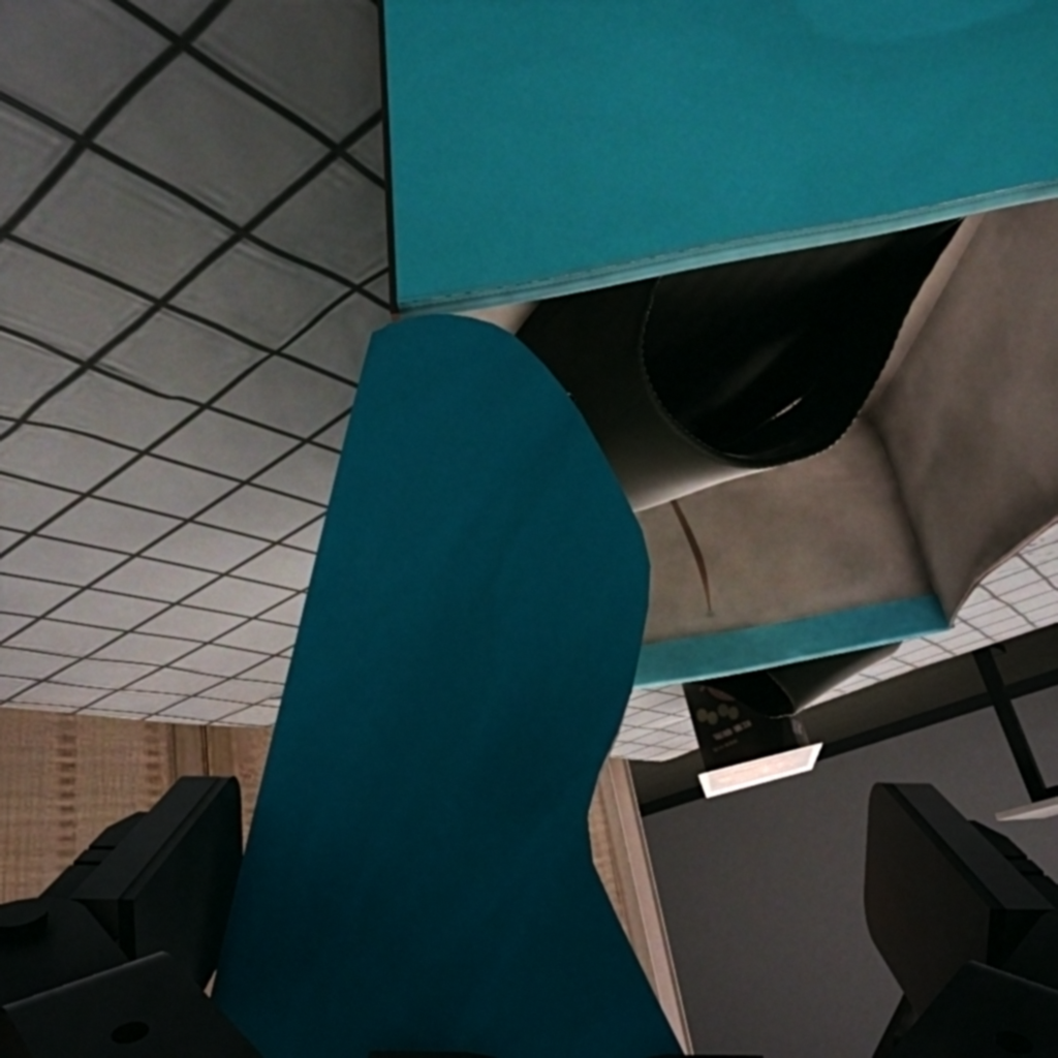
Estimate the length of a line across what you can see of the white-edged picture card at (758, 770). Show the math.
Actual size ≈ 9.0 cm
Edges: (702, 786), (817, 755)
Size in pixels = √((817 - 702)² + (786 - 755)²) = 119 px
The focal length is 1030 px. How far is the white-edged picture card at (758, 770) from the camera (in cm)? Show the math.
Distance from the camera = focal length · actual size / size in pixels = 1030 · 9.0 / 119 = 77.9 cm
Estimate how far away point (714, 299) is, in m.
0.34
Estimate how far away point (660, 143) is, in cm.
17.7
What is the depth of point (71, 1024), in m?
0.07
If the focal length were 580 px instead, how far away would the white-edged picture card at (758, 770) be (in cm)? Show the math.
Distance from the camera = focal length · actual size / size in pixels = 580 · 9.0 / 119 = 43.9 cm
